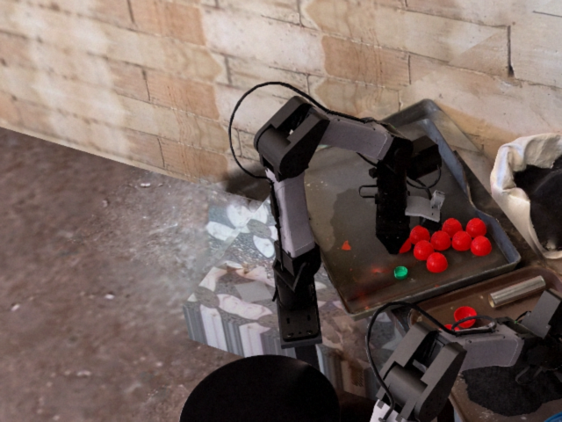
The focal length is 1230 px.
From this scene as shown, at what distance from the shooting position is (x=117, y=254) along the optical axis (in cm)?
322.3

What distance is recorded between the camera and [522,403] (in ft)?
7.10

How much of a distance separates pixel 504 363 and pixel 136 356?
1.22 metres

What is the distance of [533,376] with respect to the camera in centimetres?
211.9

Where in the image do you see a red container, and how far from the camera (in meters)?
(440, 262), 2.424 meters

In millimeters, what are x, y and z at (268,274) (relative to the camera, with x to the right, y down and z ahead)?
(-30, 152, 2938)

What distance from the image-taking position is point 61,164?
11.567ft

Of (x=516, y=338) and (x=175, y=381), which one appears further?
(x=175, y=381)

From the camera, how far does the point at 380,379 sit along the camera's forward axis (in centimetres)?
175.3

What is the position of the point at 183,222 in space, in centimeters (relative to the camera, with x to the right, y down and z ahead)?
(-26.0, 3.2, 328.2)

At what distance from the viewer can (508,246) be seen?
2.42 metres

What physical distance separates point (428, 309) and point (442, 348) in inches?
20.37

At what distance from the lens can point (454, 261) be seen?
96.40 inches

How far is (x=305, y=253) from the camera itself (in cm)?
230.2

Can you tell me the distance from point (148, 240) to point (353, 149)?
1.14 meters

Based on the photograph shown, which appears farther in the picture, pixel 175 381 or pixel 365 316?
pixel 175 381

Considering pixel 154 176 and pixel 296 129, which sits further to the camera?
pixel 154 176

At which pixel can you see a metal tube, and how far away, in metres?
(494,301), 2.328 metres

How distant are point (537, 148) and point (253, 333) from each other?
2.510ft
